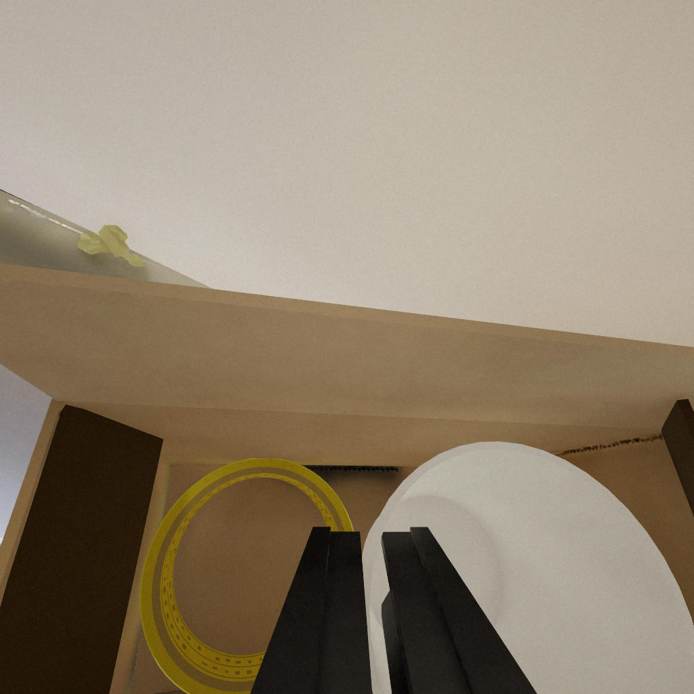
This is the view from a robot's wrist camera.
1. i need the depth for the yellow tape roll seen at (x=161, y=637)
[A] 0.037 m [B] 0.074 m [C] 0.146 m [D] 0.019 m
C
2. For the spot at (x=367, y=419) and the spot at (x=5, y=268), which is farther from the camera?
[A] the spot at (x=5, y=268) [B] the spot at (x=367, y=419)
B
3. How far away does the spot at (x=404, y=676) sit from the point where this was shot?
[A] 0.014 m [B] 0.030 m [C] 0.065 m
C
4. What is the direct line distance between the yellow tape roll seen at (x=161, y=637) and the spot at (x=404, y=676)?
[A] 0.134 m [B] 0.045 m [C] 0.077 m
A
